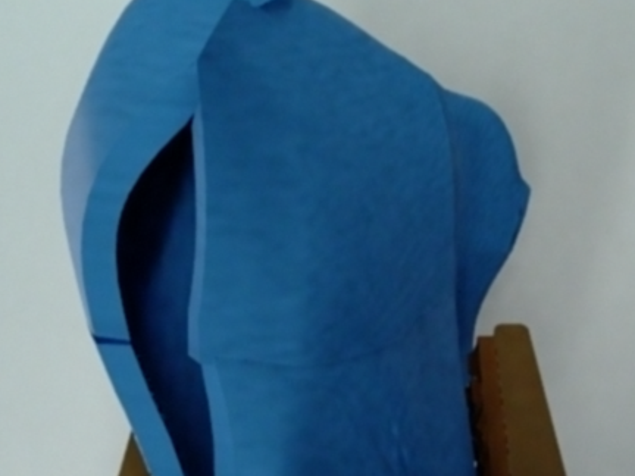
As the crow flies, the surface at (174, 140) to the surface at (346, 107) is 20 millimetres.
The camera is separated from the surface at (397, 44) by 190 millimetres.
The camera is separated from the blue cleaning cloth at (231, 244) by 91 millimetres.
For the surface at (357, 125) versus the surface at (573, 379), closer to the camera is the surface at (357, 125).
